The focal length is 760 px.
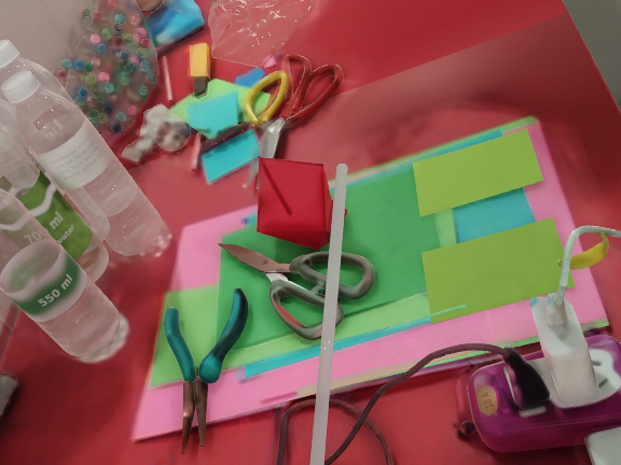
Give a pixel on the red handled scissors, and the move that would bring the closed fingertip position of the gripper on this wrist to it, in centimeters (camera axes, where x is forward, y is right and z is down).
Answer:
(307,78), offset (82.5, 0.1, -19.1)

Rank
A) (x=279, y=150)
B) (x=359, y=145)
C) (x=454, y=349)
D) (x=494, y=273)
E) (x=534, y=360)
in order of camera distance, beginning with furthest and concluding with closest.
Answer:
1. (x=279, y=150)
2. (x=359, y=145)
3. (x=494, y=273)
4. (x=534, y=360)
5. (x=454, y=349)

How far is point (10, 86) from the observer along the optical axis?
2.248ft

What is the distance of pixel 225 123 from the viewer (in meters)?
0.92

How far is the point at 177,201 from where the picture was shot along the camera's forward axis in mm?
848

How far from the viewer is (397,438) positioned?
1.724ft

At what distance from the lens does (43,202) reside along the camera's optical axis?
2.415 ft

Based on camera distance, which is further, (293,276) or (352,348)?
(293,276)

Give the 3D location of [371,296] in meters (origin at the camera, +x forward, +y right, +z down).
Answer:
(0.623, 0.050, 0.053)

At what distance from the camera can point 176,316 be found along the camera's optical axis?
2.246ft

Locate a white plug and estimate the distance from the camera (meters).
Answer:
[571,376], 0.435 meters

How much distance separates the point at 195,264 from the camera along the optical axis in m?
0.75

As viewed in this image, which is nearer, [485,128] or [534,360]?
[534,360]

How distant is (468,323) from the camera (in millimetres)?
565

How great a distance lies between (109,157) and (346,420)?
0.37 metres

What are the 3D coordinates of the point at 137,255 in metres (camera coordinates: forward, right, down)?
(0.806, -0.185, 0.025)

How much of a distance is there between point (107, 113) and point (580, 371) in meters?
0.74

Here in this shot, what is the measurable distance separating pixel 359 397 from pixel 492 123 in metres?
0.31

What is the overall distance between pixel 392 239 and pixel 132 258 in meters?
0.30
